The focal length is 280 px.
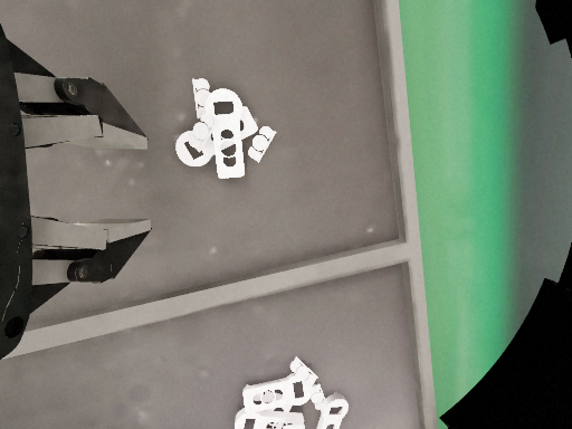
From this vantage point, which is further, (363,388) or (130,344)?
(363,388)

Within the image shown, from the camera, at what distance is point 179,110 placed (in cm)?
19.5

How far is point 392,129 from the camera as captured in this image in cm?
21.0

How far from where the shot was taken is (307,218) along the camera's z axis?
22.2 centimetres

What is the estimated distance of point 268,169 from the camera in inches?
8.28

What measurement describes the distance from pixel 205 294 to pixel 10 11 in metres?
0.215

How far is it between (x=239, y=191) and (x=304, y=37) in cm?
11.8

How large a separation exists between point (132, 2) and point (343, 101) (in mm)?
152

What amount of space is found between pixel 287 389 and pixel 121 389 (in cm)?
13.4

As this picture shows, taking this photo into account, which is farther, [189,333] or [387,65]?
[189,333]

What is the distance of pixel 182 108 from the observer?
7.67 inches

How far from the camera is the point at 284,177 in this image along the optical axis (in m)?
0.213

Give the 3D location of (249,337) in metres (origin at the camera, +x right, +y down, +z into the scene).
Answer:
(-0.030, 0.102, 0.233)

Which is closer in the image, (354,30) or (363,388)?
(354,30)

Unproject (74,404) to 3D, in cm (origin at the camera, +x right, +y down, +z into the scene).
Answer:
(-16.7, 15.1, 22.3)

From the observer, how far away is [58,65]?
180mm

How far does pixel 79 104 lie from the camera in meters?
0.106

